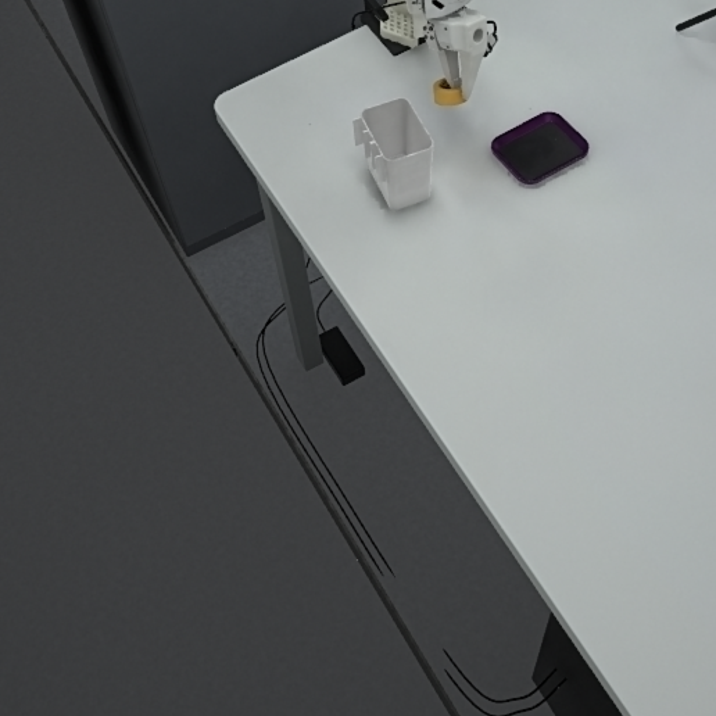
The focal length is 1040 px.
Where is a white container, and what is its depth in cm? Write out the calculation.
Position in the image: (398, 156)
Endpoints: (374, 105), (425, 199)
Size in pixels = sqrt((425 - 374)^2 + (199 - 105)^2) = 107 px
Physical size ≈ 13.3 cm
Distance from the camera = focal length * physical size / size in pixels = 1040 * 13.3 / 107 = 129.3 cm
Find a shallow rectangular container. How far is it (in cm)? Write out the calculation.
Position in the image: (558, 142)
Endpoints: (505, 166), (574, 128)
Size in pixels = sqrt((574 - 505)^2 + (166 - 128)^2) = 79 px
Physical size ≈ 10.6 cm
Distance from the camera = focal length * physical size / size in pixels = 1040 * 10.6 / 79 = 139.5 cm
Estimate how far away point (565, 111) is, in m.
1.376
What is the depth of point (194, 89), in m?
1.817
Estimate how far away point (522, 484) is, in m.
1.095
